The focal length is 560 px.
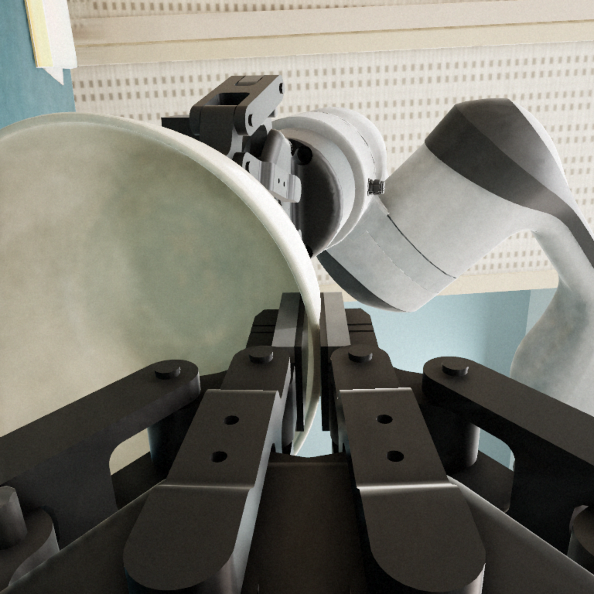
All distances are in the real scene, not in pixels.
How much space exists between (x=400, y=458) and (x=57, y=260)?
0.156 m

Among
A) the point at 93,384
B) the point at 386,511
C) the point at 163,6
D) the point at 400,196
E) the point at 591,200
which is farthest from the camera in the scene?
the point at 591,200

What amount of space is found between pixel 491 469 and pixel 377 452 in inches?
1.76

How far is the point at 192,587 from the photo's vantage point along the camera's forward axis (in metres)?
0.056

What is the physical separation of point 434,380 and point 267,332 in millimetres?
49

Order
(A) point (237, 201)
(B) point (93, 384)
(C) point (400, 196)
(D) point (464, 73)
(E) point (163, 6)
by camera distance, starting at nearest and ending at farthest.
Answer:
(A) point (237, 201), (B) point (93, 384), (C) point (400, 196), (E) point (163, 6), (D) point (464, 73)

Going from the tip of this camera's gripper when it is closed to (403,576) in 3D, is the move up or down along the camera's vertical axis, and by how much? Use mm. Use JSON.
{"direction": "down", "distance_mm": 18}

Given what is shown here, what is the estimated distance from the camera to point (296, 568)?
0.221 ft

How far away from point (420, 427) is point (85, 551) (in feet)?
0.159

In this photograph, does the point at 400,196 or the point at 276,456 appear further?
the point at 400,196

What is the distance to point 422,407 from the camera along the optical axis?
10.8 cm

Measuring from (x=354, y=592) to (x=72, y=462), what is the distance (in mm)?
51

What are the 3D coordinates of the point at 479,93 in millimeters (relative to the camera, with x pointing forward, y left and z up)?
(1026, -333, 373)

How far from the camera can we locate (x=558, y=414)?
94 millimetres

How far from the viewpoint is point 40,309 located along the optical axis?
196 millimetres

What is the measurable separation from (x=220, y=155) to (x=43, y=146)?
53 mm

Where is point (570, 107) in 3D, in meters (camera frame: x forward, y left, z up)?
(1.043, -0.508, 0.353)

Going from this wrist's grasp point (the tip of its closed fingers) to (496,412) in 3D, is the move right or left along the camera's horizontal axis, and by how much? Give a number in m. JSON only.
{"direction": "right", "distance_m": 0.030}

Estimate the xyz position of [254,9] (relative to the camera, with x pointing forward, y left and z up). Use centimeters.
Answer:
(96.1, 7.2, 49.2)

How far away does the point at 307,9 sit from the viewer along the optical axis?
3.150ft

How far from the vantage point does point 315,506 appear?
7.7cm

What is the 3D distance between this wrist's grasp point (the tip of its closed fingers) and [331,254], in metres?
0.283

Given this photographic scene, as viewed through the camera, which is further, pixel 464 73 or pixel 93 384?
pixel 464 73

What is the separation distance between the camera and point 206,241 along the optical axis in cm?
19.3

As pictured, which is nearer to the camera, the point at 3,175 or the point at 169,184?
the point at 3,175

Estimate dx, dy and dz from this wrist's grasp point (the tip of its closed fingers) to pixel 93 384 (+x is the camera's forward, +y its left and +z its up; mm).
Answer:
(48, 78, -21)

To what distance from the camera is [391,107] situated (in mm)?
1025
